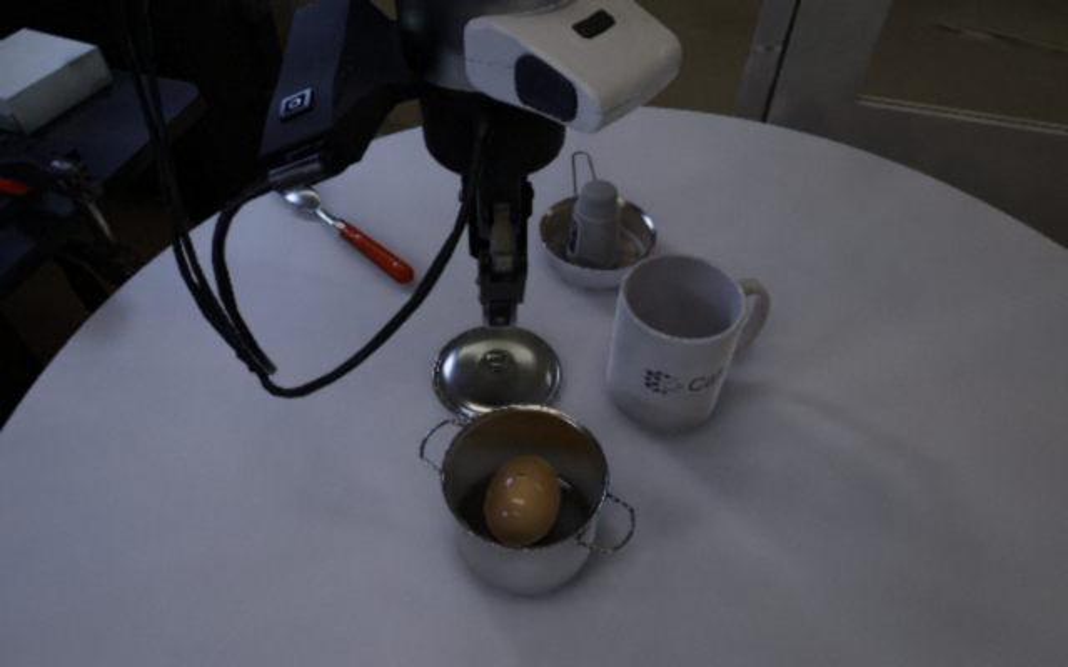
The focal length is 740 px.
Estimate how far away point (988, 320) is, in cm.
60.3
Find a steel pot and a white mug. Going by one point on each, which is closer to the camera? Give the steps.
Steel pot: pixel (459, 461), depth ≈ 44.7 cm
White mug: pixel (673, 327), depth ≈ 55.3 cm
Depths: 44.7 < 55.3
Closer to the camera: steel pot
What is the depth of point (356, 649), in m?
0.418
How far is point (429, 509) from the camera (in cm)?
47.8
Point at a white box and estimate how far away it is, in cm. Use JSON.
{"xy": [50, 67], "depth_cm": 67.8}
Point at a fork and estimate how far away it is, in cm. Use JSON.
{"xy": [379, 257], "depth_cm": 61.8}
